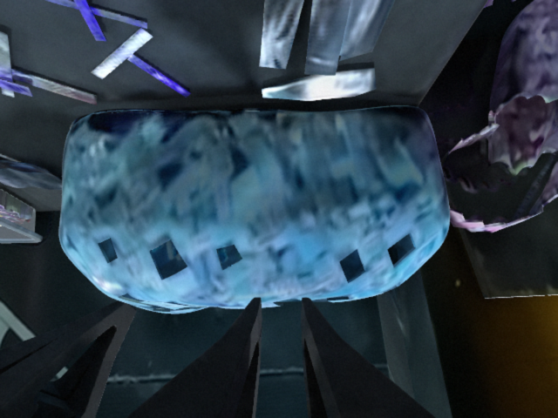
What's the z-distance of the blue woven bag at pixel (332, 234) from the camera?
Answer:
Approximately 5.5 in.
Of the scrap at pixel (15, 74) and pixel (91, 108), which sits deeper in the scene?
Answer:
Pixel (91, 108).
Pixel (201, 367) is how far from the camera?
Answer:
Approximately 2.5 in.
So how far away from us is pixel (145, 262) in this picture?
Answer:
Approximately 5.5 in.
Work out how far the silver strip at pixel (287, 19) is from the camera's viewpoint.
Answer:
Approximately 4.6 in.
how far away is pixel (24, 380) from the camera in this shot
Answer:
Approximately 5.3 in.
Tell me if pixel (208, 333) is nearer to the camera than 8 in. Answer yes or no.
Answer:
No.
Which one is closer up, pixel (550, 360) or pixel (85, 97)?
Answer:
Pixel (85, 97).
